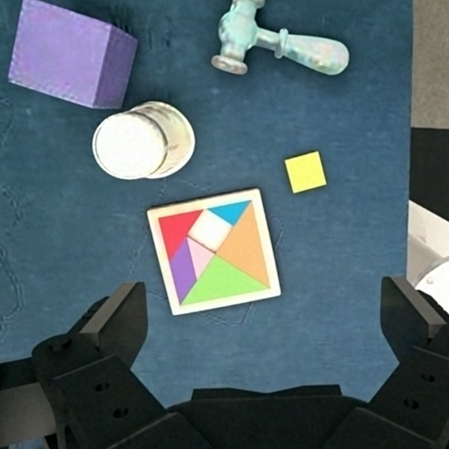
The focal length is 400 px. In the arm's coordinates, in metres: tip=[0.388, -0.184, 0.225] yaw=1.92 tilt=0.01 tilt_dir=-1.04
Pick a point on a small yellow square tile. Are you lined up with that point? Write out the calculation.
Small yellow square tile: pixel (299, 171)
Where the gripper would land: (264, 182)
Error right in the image ≈ 0.036 m
Error up in the image ≈ 0.012 m
Image right, in the arm's axes = (cos(yaw), sin(yaw)) = (cos(1.92), sin(1.92)) = (-0.342, 0.940)
Image up, in the arm's axes = (-sin(yaw), cos(yaw)) = (-0.940, -0.342)
Move = error right × image right + error up × image up = 0.036 × (-0.342, 0.940) + 0.012 × (-0.940, -0.342) = (-0.024, 0.030) m
New position = tip + move = (0.388, -0.184) + (-0.024, 0.030) = (0.364, -0.154) m
Length of the move = √((-0.024)² + 0.030²) = 0.038 m
Lined up (within 0.02 m)? 0.038 ≥ 0.02, so no
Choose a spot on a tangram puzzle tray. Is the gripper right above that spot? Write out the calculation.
Tangram puzzle tray: pixel (214, 231)
Where the gripper would land: (264, 182)
Error right in the image ≈ -0.054 m
Error up in the image ≈ -0.053 m
Image right, in the arm's axes = (cos(yaw), sin(yaw)) = (cos(1.92), sin(1.92)) = (-0.342, 0.940)
Image up, in the arm's axes = (-sin(yaw), cos(yaw)) = (-0.940, -0.342)
Move = error right × image right + error up × image up = -0.054 × (-0.342, 0.940) + (-0.053) × (-0.940, -0.342) = (0.068, -0.033) m
New position = tip + move = (0.388, -0.184) + (0.068, -0.033) = (0.456, -0.217) m
Length of the move = √(0.068² + (-0.033)²) = 0.076 m
Lined up (within 0.02 m)? 0.076 ≥ 0.02, so no
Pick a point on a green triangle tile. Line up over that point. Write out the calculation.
Green triangle tile: pixel (221, 281)
Where the gripper would land: (264, 182)
Error right in the image ≈ -0.047 m
Error up in the image ≈ -0.106 m
Image right, in the arm's axes = (cos(yaw), sin(yaw)) = (cos(1.92), sin(1.92)) = (-0.342, 0.940)
Image up, in the arm's axes = (-sin(yaw), cos(yaw)) = (-0.940, -0.342)
Move = error right × image right + error up × image up = -0.047 × (-0.342, 0.940) + (-0.106) × (-0.940, -0.342) = (0.116, -0.008) m
New position = tip + move = (0.388, -0.184) + (0.116, -0.008) = (0.504, -0.192) m
Length of the move = √(0.116² + (-0.008)²) = 0.116 m
Lined up before moving (within 0.02 m)? 0.116 ≥ 0.02, so no
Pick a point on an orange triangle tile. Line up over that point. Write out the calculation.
Orange triangle tile: pixel (246, 240)
Where the gripper would land: (264, 182)
Error right in the image ≈ -0.020 m
Error up in the image ≈ -0.061 m
Image right, in the arm's axes = (cos(yaw), sin(yaw)) = (cos(1.92), sin(1.92)) = (-0.342, 0.940)
Image up, in the arm's axes = (-sin(yaw), cos(yaw)) = (-0.940, -0.342)
Move = error right × image right + error up × image up = -0.020 × (-0.342, 0.940) + (-0.061) × (-0.940, -0.342) = (0.064, 0.002) m
New position = tip + move = (0.388, -0.184) + (0.064, 0.002) = (0.452, -0.182) m
Length of the move = √(0.064² + 0.002²) = 0.064 m
Lined up before moving (within 0.02 m)? 0.064 ≥ 0.02, so no
